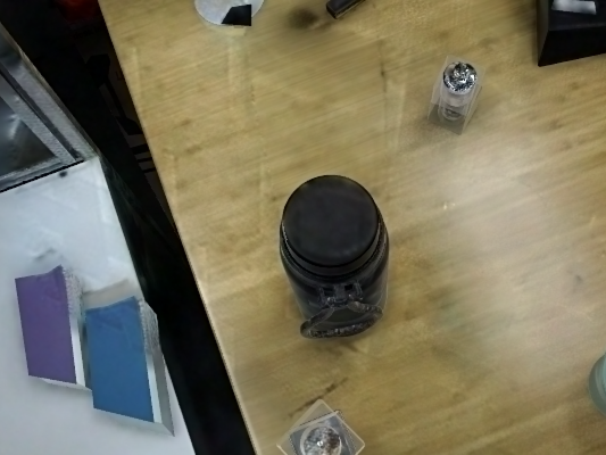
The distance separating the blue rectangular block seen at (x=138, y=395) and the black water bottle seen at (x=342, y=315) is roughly 225 mm.
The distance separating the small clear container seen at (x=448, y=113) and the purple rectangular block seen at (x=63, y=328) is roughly 417 mm.
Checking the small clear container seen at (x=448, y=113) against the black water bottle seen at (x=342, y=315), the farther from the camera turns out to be the small clear container.
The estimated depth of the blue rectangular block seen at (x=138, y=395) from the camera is 807 mm.
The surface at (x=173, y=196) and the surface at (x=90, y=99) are 995 mm apart.
